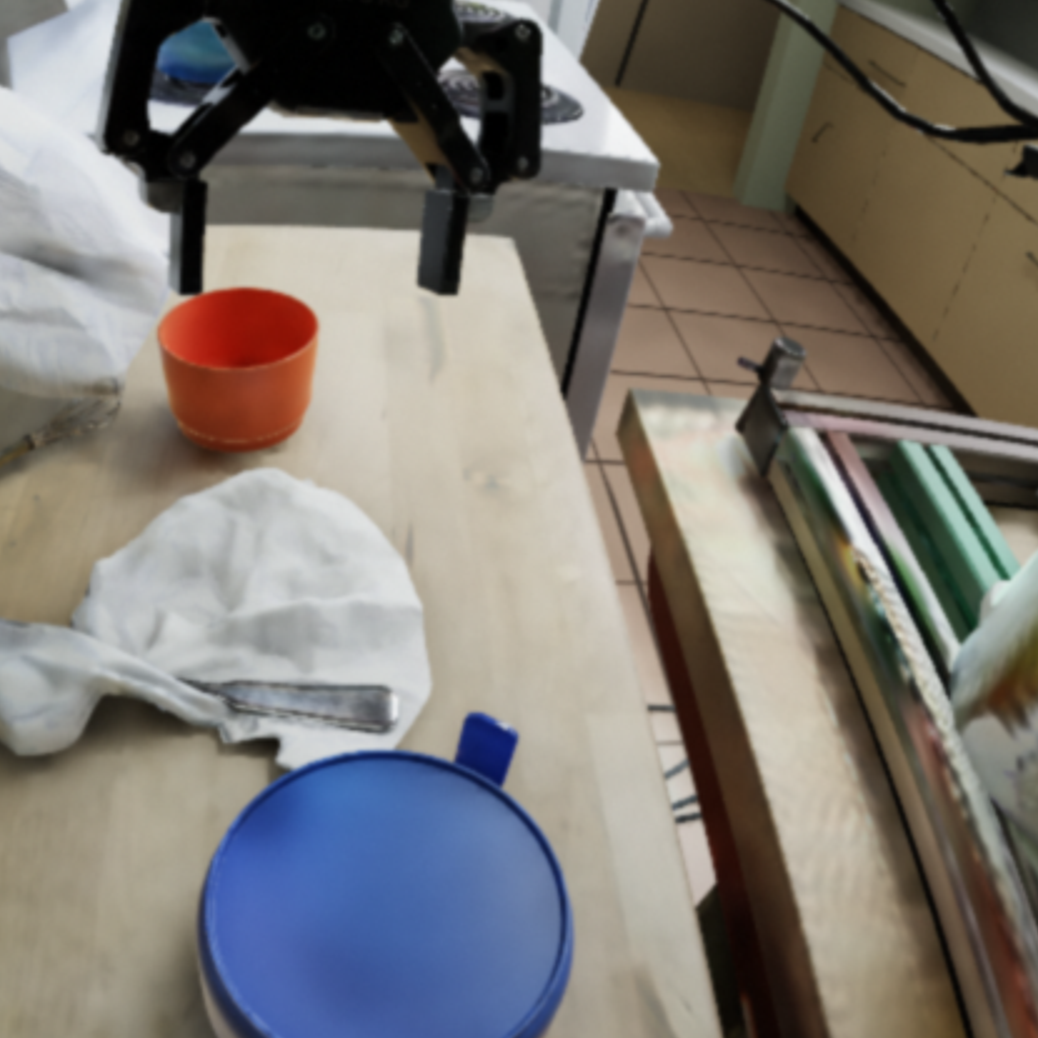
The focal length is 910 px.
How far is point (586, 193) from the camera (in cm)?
77.9
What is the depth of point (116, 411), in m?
0.423
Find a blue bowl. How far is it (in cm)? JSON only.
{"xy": [408, 954], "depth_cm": 21.7}
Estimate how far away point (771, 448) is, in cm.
49.9
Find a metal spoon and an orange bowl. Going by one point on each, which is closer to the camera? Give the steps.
Metal spoon: at (288, 699), depth ≈ 31.3 cm
Orange bowl: at (238, 343), depth ≈ 43.7 cm
Compare the depths: 31.3 < 43.7
Answer: metal spoon
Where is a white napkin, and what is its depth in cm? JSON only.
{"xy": [181, 609], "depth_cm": 34.0}
